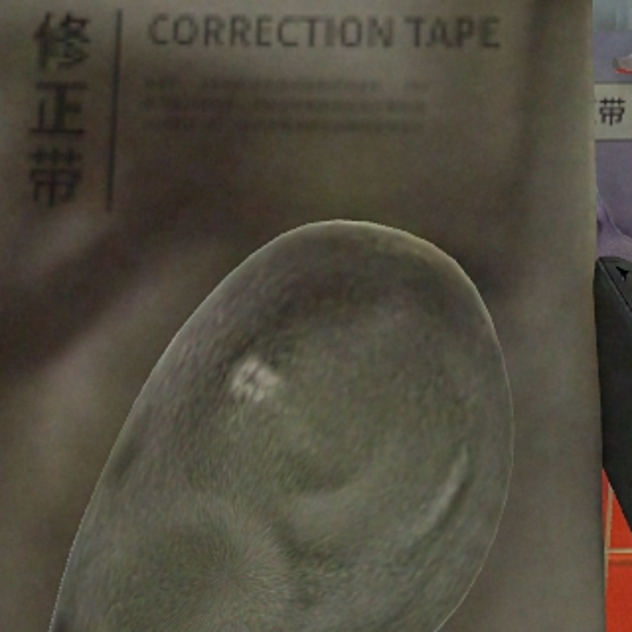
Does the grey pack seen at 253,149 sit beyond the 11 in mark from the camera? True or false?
false
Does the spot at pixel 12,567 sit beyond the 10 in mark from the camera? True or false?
false
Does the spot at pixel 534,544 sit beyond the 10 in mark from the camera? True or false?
false
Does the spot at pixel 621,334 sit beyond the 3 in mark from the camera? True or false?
true
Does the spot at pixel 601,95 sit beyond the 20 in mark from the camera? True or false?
false
